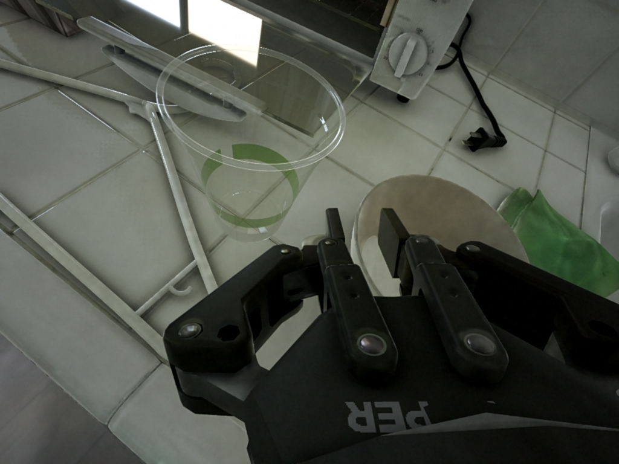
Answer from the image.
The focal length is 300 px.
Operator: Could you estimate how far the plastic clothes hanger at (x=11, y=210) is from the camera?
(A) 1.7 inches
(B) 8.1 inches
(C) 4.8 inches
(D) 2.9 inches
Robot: (B)
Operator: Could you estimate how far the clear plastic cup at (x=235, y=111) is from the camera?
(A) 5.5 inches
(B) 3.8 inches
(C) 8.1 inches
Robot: (C)
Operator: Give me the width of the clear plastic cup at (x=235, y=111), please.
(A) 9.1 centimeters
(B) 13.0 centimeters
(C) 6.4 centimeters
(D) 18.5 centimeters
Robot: (A)
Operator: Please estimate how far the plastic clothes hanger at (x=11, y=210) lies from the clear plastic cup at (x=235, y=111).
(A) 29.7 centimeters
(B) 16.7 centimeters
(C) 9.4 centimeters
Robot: (B)
